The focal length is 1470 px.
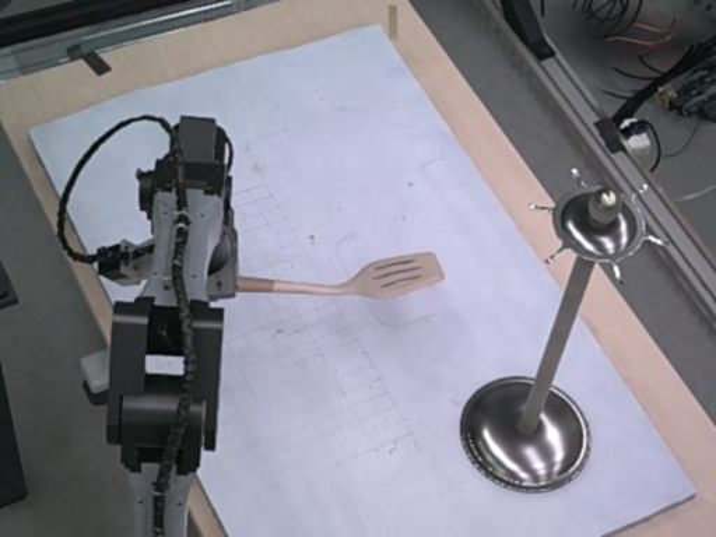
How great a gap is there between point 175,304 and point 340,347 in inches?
20.71

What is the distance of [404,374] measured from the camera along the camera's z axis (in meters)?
1.706

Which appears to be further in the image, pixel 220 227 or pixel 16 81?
pixel 16 81

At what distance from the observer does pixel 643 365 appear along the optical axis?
1.768 m

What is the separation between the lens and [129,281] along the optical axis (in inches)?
61.66

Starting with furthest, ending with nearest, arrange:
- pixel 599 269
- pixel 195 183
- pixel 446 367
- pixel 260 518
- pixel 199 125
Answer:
pixel 599 269, pixel 446 367, pixel 260 518, pixel 199 125, pixel 195 183

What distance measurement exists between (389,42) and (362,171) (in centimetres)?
23.6

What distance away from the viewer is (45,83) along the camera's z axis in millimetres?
1943

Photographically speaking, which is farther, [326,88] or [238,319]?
[326,88]

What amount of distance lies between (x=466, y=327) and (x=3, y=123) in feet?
2.156

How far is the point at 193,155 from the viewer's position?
1446 mm

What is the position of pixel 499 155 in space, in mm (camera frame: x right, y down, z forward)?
(188, -149, 1942)

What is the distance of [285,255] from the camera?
5.873ft

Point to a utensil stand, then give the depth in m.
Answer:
(529,416), 1.626 m

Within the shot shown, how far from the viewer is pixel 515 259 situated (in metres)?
1.818

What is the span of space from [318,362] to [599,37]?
1.480 m

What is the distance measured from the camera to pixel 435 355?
172.4 centimetres

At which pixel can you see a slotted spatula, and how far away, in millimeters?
(430, 271), 1654 millimeters

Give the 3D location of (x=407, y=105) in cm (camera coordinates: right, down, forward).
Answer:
(6.6, -21.7, 195.2)
